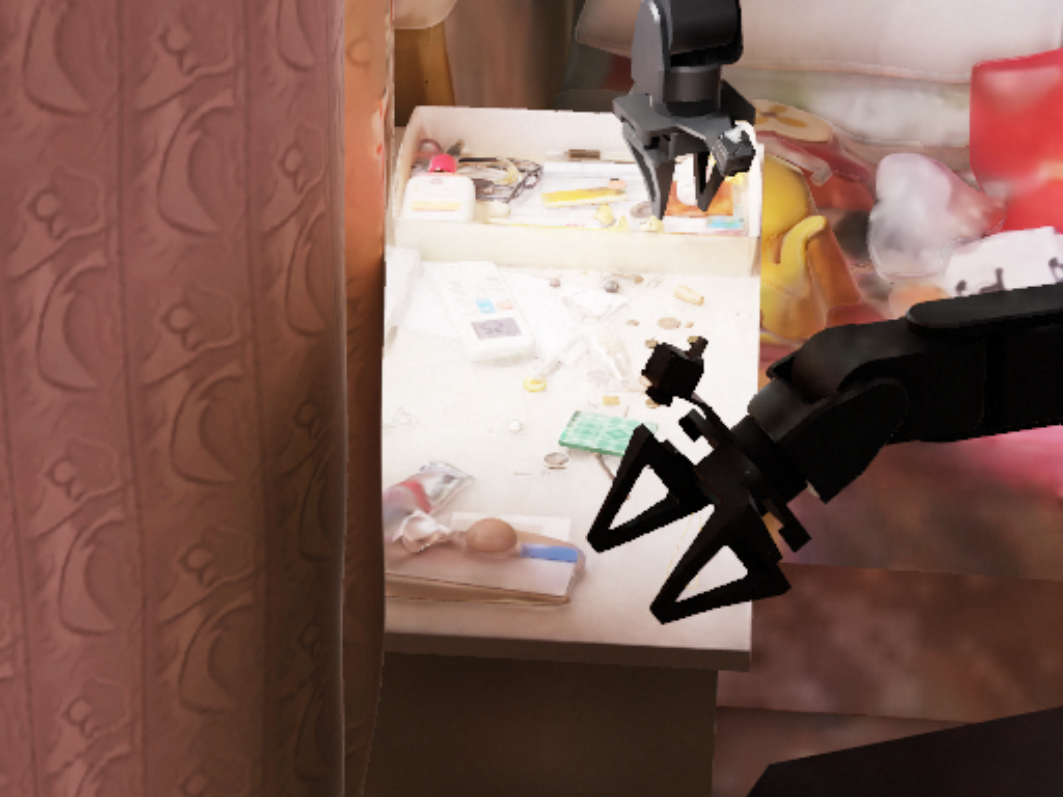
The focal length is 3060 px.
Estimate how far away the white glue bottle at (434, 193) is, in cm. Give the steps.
True span ≈ 6.1 cm
Edges: (404, 192), (475, 196)
Apparent span = sqrt((475 - 404)^2 + (196 - 192)^2) = 71 px
Depth = focal length * true span / apparent span = 3060 * 6.1 / 71 = 262.9 cm
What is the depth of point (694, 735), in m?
2.184
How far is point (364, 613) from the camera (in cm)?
207.4
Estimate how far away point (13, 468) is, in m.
1.606
